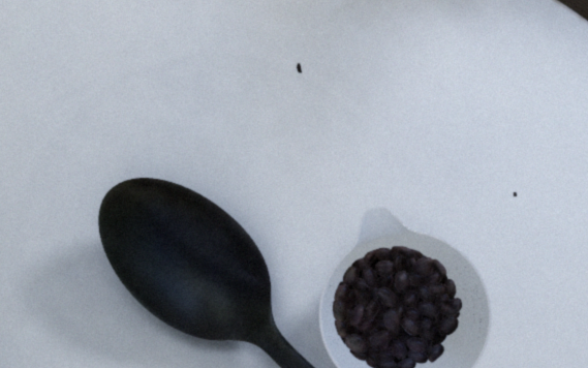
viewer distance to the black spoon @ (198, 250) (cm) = 50.0
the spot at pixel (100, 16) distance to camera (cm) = 52.3
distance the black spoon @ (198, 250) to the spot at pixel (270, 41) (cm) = 13.1
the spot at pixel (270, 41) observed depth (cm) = 51.5
